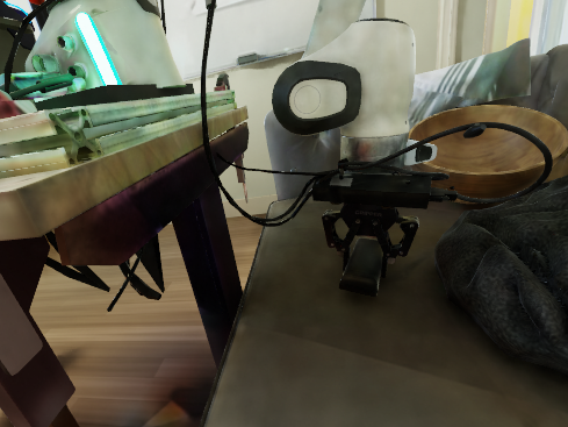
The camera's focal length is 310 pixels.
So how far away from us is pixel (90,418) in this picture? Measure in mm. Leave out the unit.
837
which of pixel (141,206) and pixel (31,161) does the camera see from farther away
pixel (141,206)
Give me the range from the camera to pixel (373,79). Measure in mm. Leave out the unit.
390
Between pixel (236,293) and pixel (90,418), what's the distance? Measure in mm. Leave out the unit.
749
